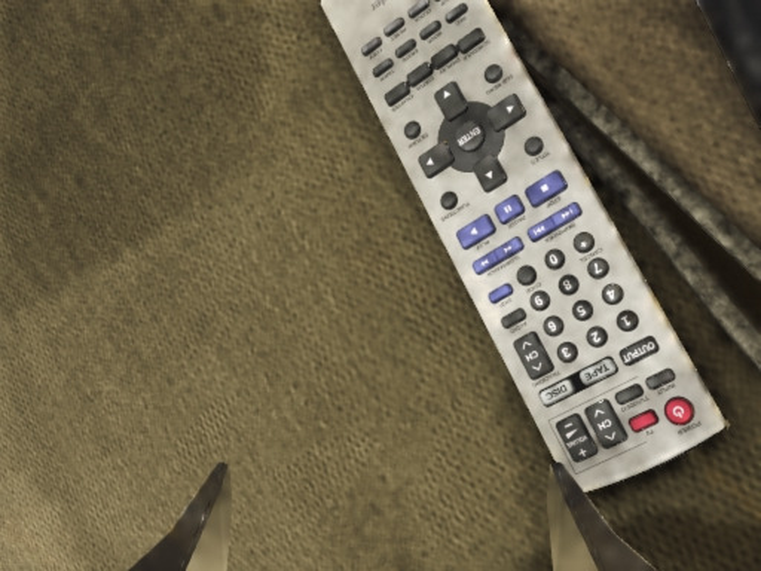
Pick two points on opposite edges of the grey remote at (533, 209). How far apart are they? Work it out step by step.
Physical span: about 5.0 cm
Edge pixels: (450, 257), (588, 178)
Span in the image = sqrt((588 - 450)^2 + (257 - 178)^2) = 159 px
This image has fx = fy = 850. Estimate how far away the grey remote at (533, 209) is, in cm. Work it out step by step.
Distance from the camera = focal length * physical span / span in the image = 850 * 5.0 / 159 = 26.7 cm
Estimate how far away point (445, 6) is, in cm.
27.8
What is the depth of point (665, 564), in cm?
25.3
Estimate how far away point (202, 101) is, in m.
0.342
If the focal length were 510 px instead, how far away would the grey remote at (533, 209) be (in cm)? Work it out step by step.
Distance from the camera = focal length * physical span / span in the image = 510 * 5.0 / 159 = 16.0 cm
